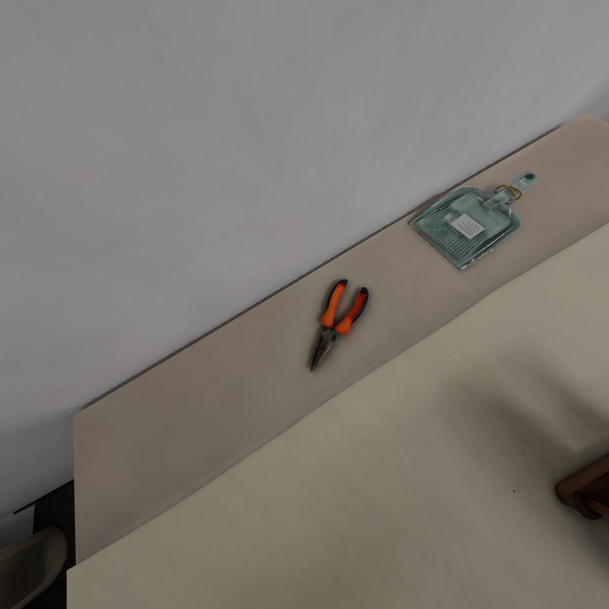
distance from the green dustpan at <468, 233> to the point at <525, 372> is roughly 22.2 centimeters
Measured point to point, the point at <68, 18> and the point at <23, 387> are 37.6 centimeters apart.
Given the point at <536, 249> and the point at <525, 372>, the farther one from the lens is the point at <536, 249>.
